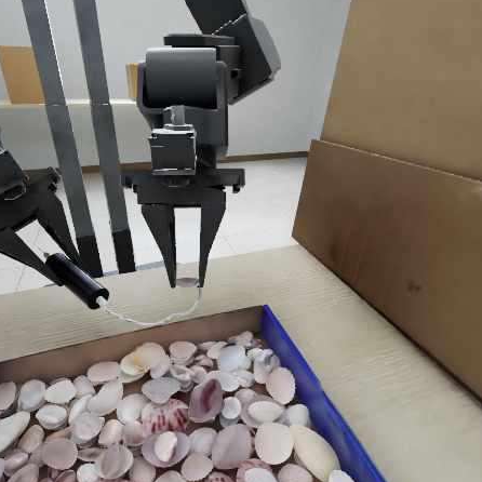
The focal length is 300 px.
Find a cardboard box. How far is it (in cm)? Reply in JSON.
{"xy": [48, 367], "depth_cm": 27.6}
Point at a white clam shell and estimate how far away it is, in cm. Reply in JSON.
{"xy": [38, 391], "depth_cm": 26.5}
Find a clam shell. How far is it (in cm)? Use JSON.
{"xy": [242, 446], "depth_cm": 22.8}
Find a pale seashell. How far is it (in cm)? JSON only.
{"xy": [134, 437], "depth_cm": 23.4}
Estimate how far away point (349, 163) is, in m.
0.397
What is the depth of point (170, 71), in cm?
24.6
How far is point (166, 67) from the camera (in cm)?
24.5
